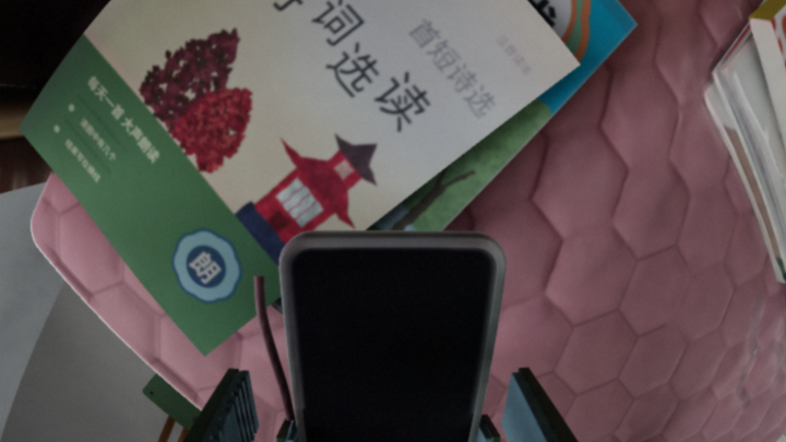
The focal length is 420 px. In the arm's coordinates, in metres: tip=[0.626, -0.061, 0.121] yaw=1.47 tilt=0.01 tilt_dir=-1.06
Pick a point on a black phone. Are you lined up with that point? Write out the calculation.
Black phone: at (389, 363)
Spot straight below the gripper: (379, 358)
Error right in the picture ~ 0.003 m
Error up in the picture ~ -0.003 m
Picture right, in the arm's axes = (cos(yaw), sin(yaw)) = (cos(1.47), sin(1.47)) = (0.101, 0.995)
Picture up, in the arm's axes = (-sin(yaw), cos(yaw)) = (-0.995, 0.101)
Move = error right * picture right + error up * picture up = 0.003 * (0.101, 0.995) + (-0.003) * (-0.995, 0.101) = (0.003, 0.003) m
Goal = tip + move = (0.626, -0.061) + (0.003, 0.003) = (0.629, -0.058) m
Distance to move = sqrt(0.003**2 + 0.003**2) = 0.004 m
Lined up (within 0.02 m)? 0.004 < 0.02, so yes
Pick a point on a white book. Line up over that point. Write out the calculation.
White book: at (754, 87)
Spot straight below the gripper: (379, 358)
Error right in the picture ~ 0.277 m
Error up in the picture ~ 0.144 m
Picture right, in the arm's axes = (cos(yaw), sin(yaw)) = (cos(1.47), sin(1.47)) = (0.101, 0.995)
Picture up, in the arm's axes = (-sin(yaw), cos(yaw)) = (-0.995, 0.101)
Move = error right * picture right + error up * picture up = 0.277 * (0.101, 0.995) + 0.144 * (-0.995, 0.101) = (-0.115, 0.290) m
Goal = tip + move = (0.626, -0.061) + (-0.115, 0.290) = (0.511, 0.229) m
Distance to move = sqrt((-0.115)**2 + 0.290**2) = 0.312 m
Lined up already (within 0.02 m)? 0.312 >= 0.02, so no
